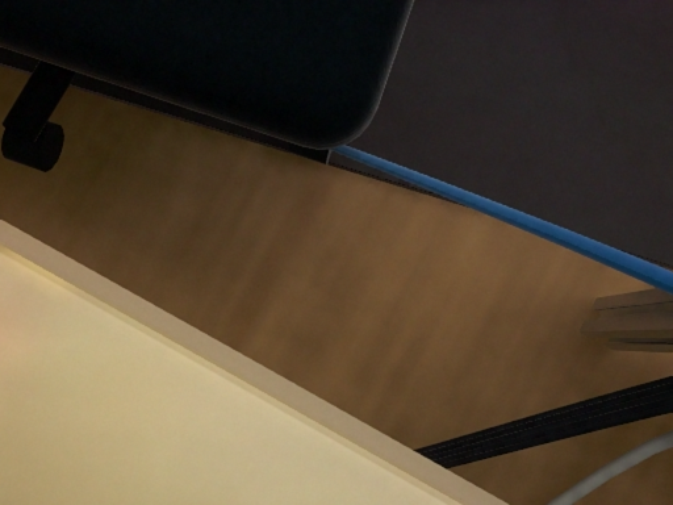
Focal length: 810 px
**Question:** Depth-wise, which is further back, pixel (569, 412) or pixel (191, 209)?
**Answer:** pixel (191, 209)

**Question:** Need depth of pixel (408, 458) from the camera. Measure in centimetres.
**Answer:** approximately 10.4 centimeters

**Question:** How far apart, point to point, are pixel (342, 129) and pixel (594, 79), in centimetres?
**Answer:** approximately 51.2 centimeters

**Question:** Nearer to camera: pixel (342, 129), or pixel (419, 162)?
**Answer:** pixel (342, 129)

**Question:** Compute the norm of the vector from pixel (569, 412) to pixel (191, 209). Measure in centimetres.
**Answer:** approximately 42.0 centimeters

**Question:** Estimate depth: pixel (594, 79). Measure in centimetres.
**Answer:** approximately 81.6 centimeters

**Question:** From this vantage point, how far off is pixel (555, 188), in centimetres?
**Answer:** approximately 80.4 centimeters

